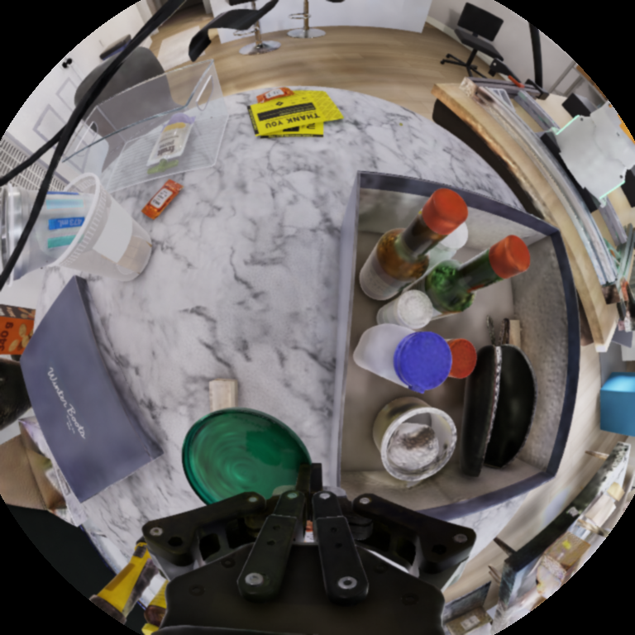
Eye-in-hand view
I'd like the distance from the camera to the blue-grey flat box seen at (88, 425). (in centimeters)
~23.8 centimeters.
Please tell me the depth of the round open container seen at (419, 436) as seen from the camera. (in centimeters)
~22.8 centimeters.
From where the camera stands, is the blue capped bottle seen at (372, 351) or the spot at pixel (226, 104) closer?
The blue capped bottle seen at (372, 351).
